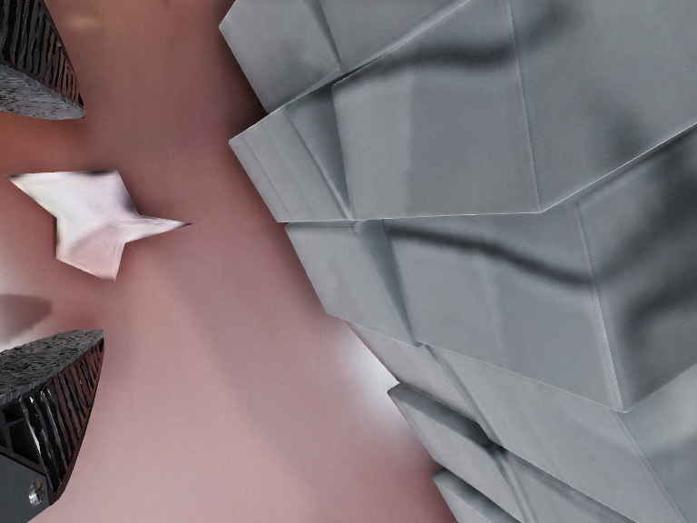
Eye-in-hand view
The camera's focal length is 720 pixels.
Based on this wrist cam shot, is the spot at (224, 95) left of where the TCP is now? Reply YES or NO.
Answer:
NO
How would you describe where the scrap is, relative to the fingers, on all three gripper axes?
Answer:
Approximately 8mm to the left, 5mm down and 13mm forward.
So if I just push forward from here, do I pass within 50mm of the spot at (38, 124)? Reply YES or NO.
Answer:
YES
